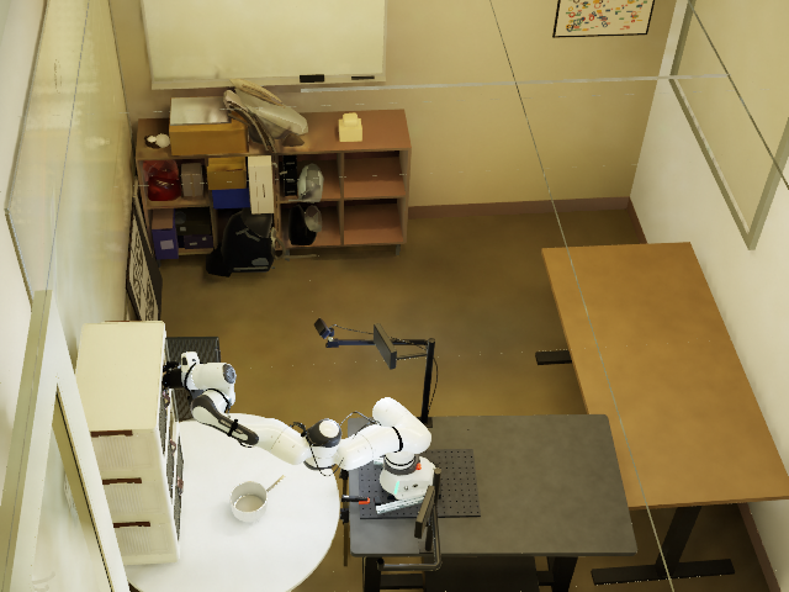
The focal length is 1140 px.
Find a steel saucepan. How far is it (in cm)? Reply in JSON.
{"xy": [244, 505], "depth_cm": 445.5}
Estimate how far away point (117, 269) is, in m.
5.225
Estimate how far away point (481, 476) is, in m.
4.444
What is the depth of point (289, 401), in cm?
576.3
